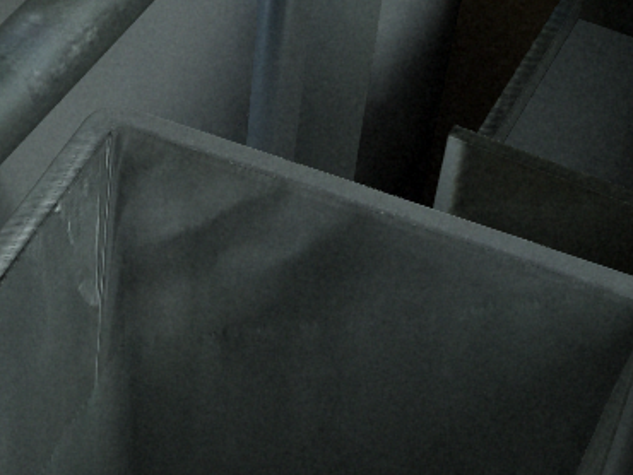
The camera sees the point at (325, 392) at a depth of 40.3 inches.
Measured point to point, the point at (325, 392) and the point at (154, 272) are 5.2 inches apart.
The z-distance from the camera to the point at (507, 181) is 38.8 inches.
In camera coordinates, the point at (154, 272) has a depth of 39.8 inches.
